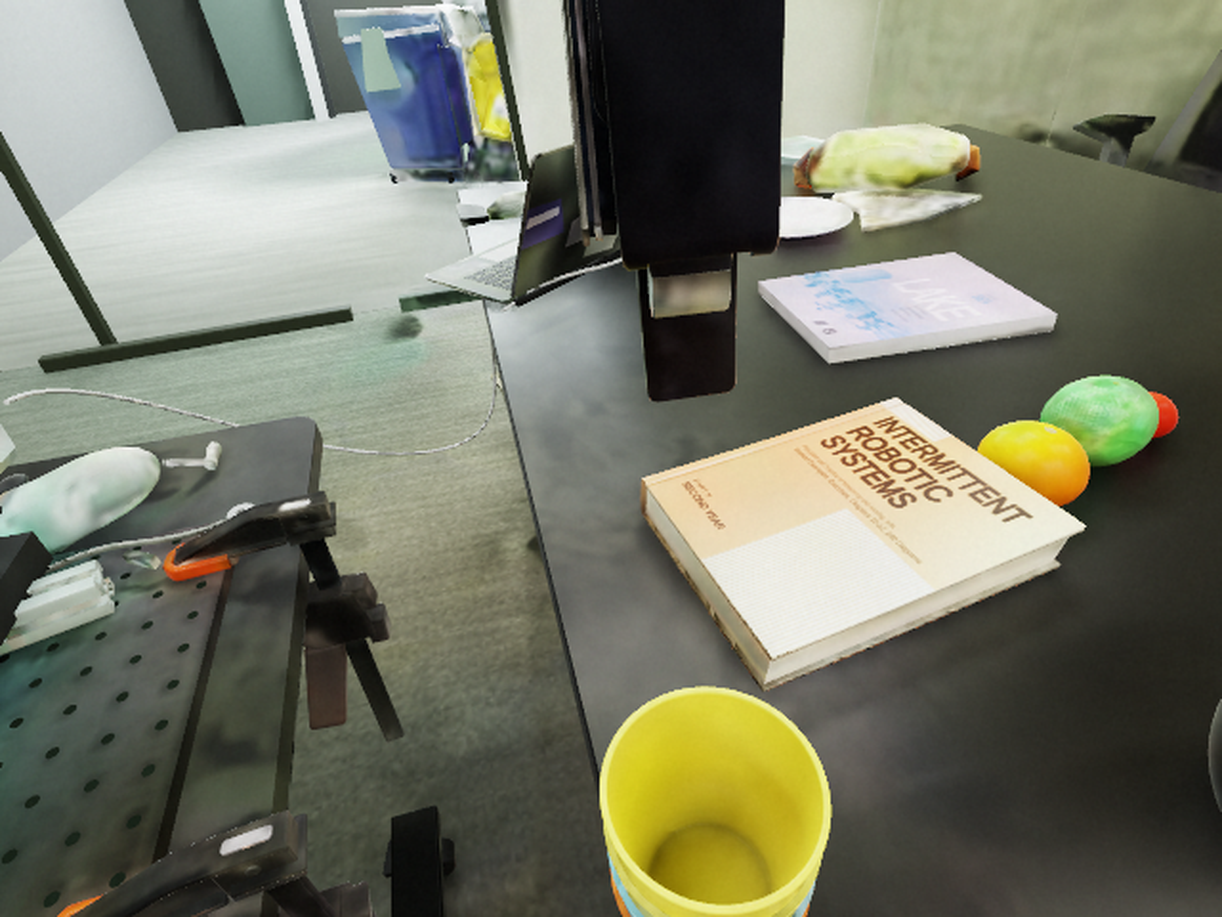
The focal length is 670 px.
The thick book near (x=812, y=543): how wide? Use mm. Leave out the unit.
250

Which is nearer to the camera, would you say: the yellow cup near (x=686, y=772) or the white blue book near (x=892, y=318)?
yellow cup

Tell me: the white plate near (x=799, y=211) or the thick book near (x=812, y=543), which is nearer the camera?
thick book

